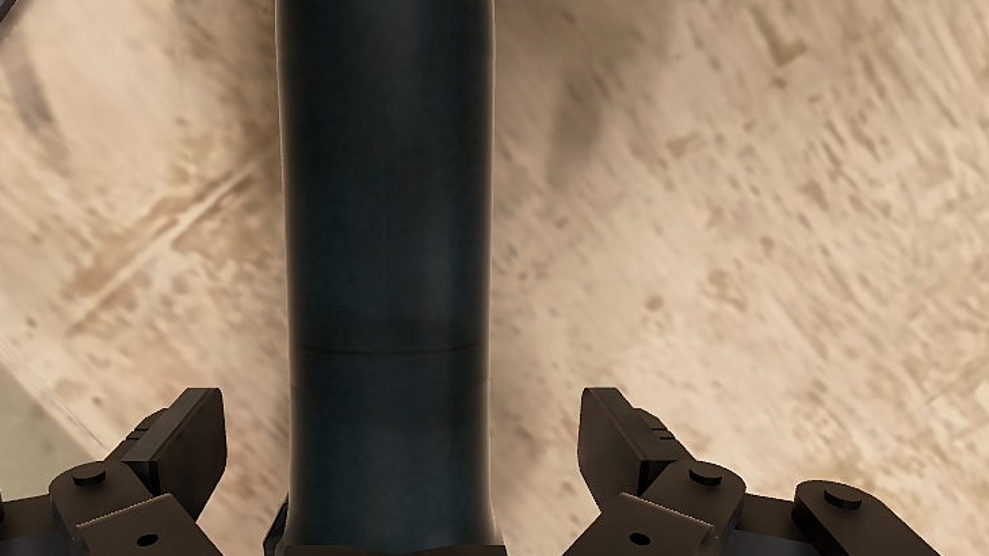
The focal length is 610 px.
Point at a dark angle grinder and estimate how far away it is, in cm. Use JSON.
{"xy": [354, 35], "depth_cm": 13.7}
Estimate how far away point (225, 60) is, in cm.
19.2
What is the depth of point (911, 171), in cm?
19.9
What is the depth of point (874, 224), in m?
0.20
